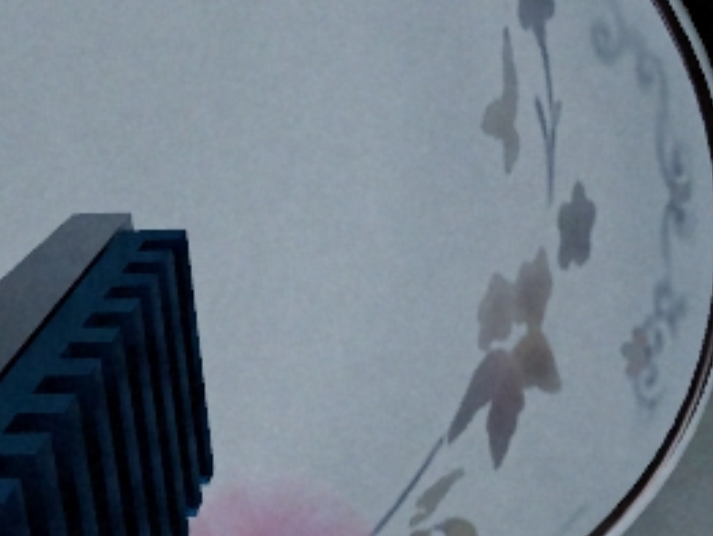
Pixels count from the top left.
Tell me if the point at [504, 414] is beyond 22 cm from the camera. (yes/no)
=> No.
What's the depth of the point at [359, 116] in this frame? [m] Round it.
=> Looks like 0.18 m.
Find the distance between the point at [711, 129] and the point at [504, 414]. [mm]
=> About 44 mm apart.
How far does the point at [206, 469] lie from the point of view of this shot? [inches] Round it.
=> Roughly 3 in.
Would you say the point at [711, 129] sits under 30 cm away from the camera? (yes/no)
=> Yes.
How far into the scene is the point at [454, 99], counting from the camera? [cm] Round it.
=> Its depth is about 17 cm.
